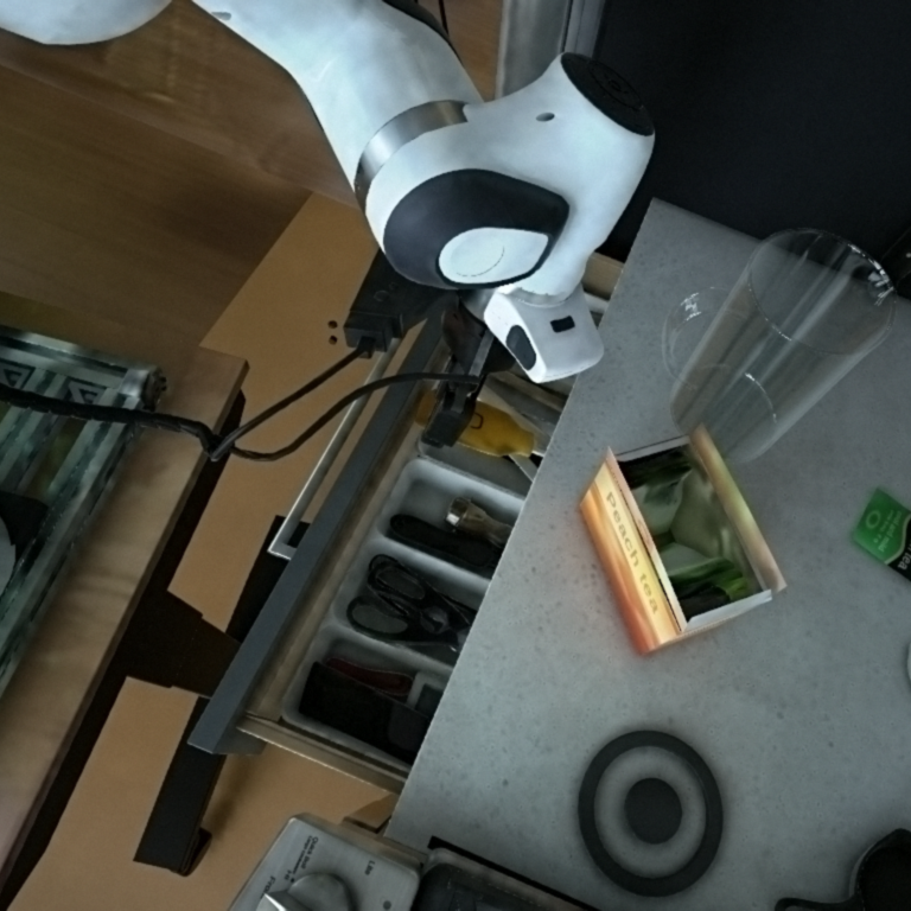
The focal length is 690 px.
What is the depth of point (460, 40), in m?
2.167
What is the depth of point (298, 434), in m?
1.558
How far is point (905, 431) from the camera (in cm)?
69.8
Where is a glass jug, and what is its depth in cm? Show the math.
Location: (736, 386)
Edge pixels: (672, 422), (858, 248)
Size in the image = sqrt((858 - 672)**2 + (422 - 248)**2) = 255 px
Real size ~ 21.2 cm
Distance = focal length * real size / size in the image = 690 * 21.2 / 255 = 57.4 cm
